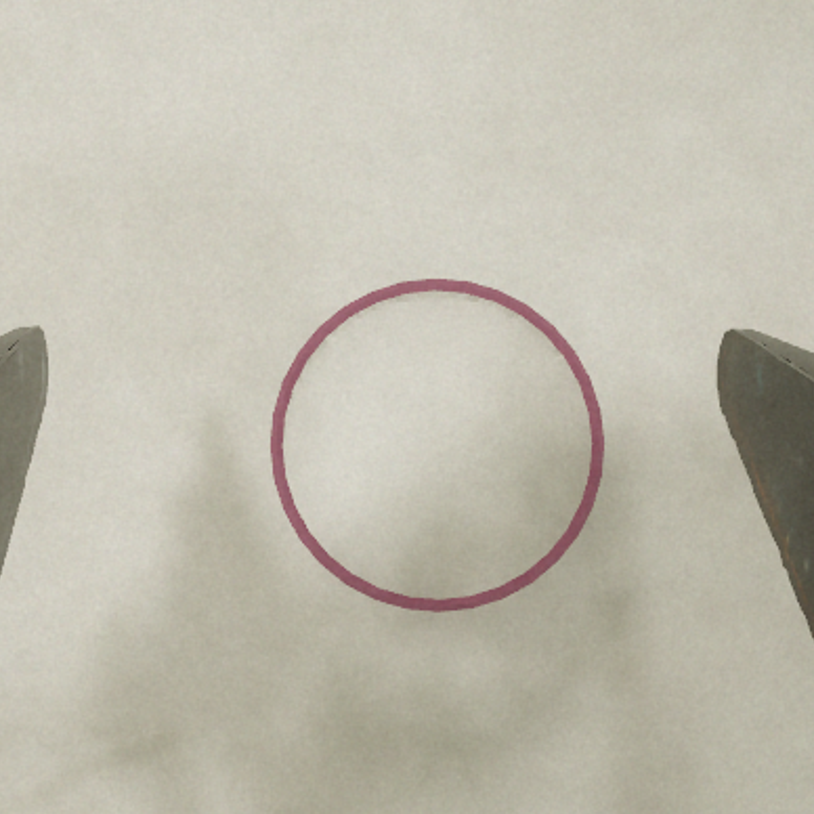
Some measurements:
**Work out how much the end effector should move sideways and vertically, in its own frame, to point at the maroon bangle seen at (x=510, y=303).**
2.2 centimeters to the right; 1.7 centimeters down

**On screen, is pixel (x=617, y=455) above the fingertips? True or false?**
false

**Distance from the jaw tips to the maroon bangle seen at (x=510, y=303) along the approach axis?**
5.6 centimeters

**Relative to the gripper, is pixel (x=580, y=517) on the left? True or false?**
false

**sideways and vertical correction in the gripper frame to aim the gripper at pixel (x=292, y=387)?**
0.9 centimeters to the left; 2.8 centimeters down

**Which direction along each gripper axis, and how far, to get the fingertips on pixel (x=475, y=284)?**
1.7 centimeters to the right; 1.5 centimeters down; 5.8 centimeters forward

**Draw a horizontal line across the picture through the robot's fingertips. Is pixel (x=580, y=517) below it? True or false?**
true

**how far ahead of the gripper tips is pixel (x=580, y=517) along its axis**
4.2 centimeters

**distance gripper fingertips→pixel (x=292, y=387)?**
5.9 centimeters

